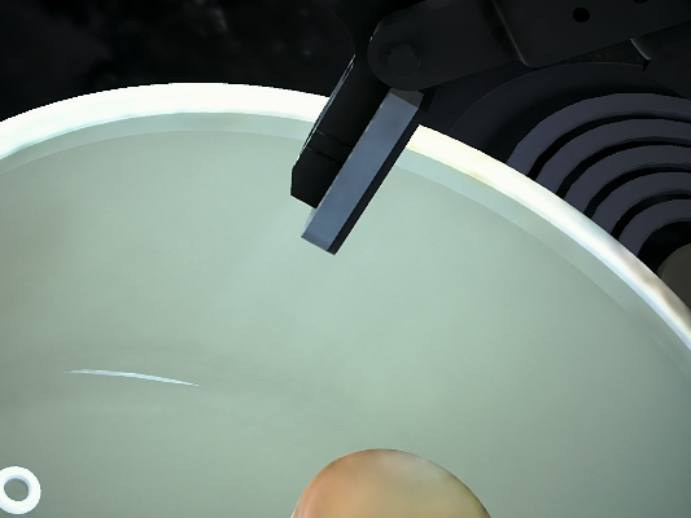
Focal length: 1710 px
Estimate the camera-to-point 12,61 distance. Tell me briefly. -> 53.5 cm or so.
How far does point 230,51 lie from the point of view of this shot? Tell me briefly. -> About 57.4 cm.
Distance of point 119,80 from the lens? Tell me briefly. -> It's roughly 54.8 cm from the lens.
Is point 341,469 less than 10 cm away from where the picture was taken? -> no
